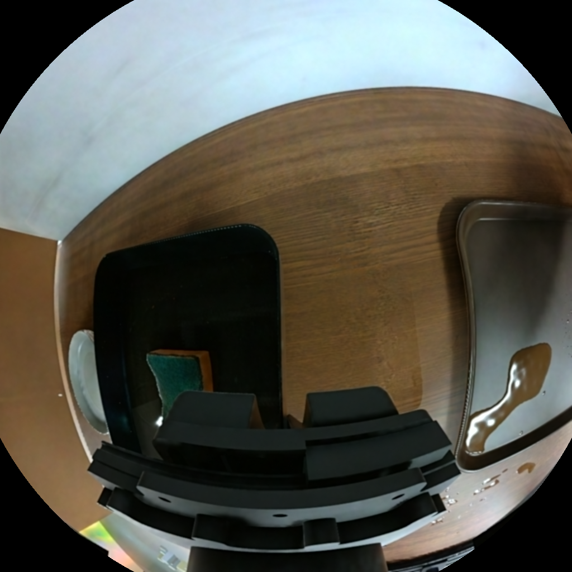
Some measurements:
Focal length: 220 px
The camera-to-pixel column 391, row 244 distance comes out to 0.19 meters.
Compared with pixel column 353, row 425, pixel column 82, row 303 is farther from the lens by 0.28 meters.
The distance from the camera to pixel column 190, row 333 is 0.16 meters.
